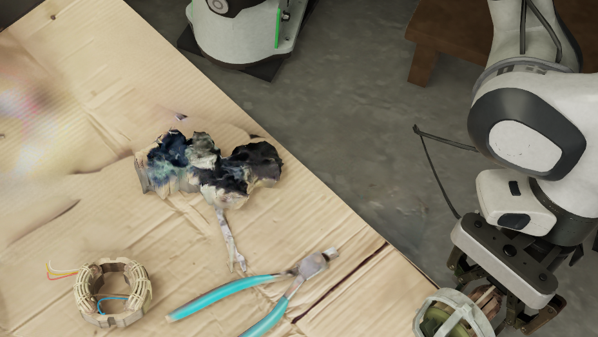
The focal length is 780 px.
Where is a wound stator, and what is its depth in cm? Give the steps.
Position in the image: (85, 277)
Edge pixels: (97, 260), (101, 327)
Apparent span = sqrt((101 - 97)^2 + (327 - 260)^2) = 67 px
True span ≈ 8.8 cm
Depth = focal length * true span / apparent span = 780 * 8.8 / 67 = 102.4 cm
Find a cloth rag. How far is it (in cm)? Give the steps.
Position in the image: (243, 171)
Edge pixels: (134, 157), (279, 180)
Apparent span = sqrt((279 - 134)^2 + (180 - 157)^2) = 147 px
True span ≈ 20.5 cm
Depth = focal length * true span / apparent span = 780 * 20.5 / 147 = 108.8 cm
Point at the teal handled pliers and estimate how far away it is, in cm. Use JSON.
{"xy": [301, 270], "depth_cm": 105.9}
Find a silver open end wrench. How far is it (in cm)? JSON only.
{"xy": [220, 213], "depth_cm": 110.5}
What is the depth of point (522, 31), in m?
0.782
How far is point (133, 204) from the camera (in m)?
1.119
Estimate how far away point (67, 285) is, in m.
1.056
